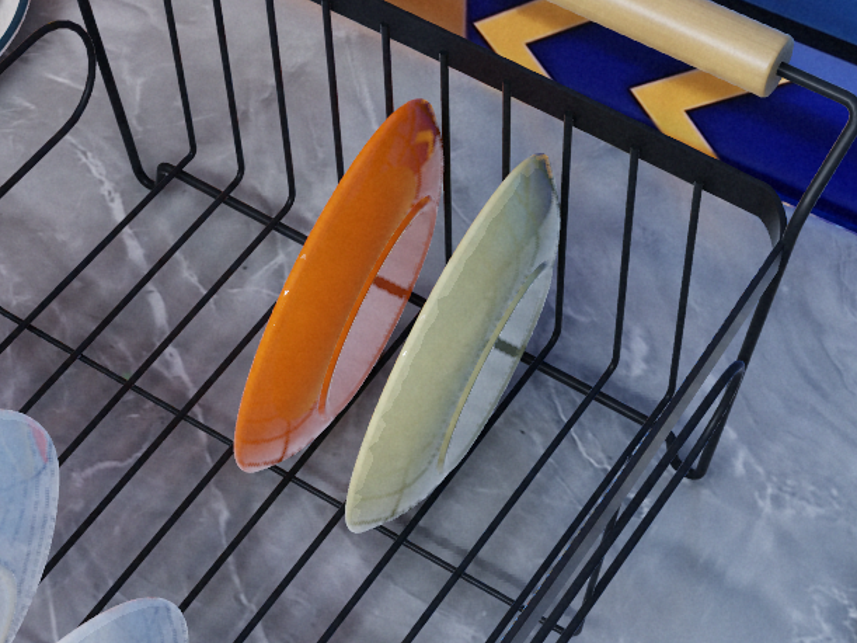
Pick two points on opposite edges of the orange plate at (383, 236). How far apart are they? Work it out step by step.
Real span ≈ 14.3 cm
Edges: (257, 471), (435, 115)
Apparent span = √((435 − 257)² + (471 − 115)²) = 398 px
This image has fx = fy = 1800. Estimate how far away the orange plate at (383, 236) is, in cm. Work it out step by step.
Distance from the camera = focal length × real span / apparent span = 1800 × 14.3 / 398 = 64.7 cm
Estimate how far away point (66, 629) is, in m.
0.68
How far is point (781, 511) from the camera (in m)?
0.71
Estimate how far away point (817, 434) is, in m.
0.73
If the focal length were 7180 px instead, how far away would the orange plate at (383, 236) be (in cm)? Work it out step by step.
Distance from the camera = focal length × real span / apparent span = 7180 × 14.3 / 398 = 258.0 cm
